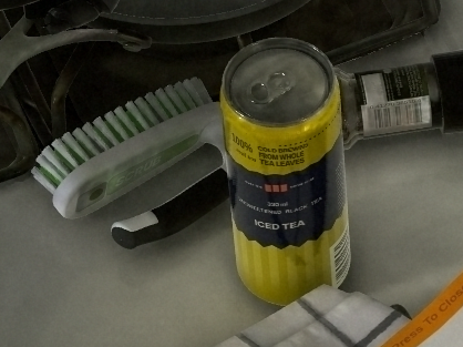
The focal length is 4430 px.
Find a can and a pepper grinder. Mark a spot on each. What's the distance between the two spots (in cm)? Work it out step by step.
Can: pixel (284, 218), depth ≈ 213.1 cm
Pepper grinder: pixel (384, 109), depth ≈ 222.7 cm
Gap in the image plane ≈ 7.3 cm
Depth gap = 222.7 − 213.1 = 9.6 cm
Total distance = √(gap in the image plane² + depth gap²) = √(7.3² + 9.6²) = 12.1 cm
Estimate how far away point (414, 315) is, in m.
2.194
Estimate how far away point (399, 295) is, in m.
2.200
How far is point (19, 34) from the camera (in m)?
2.170
